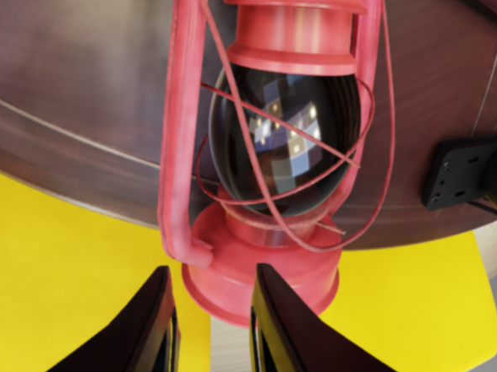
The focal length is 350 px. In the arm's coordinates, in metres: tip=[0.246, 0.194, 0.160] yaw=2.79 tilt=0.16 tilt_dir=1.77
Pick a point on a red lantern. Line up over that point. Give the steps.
Red lantern: at (289, 46)
Going straight down, the gripper lands at: (193, 150)
Error right in the image ≈ 0.043 m
Error up in the image ≈ 0.045 m
Image right, in the arm's axes = (cos(yaw), sin(yaw)) = (cos(2.79), sin(2.79)) = (-0.939, 0.344)
Image up, in the arm's axes = (-sin(yaw), cos(yaw)) = (-0.344, -0.939)
Move = error right · image right + error up · image up = 0.043 · (-0.939, 0.344) + 0.045 · (-0.344, -0.939) = (-0.056, -0.027) m
Goal = tip + move = (0.246, 0.194) + (-0.056, -0.027) = (0.190, 0.167) m
Length of the move = √((-0.056)² + (-0.027)²) = 0.062 m
Already lined up (within 0.02 m)? 0.062 ≥ 0.02, so no
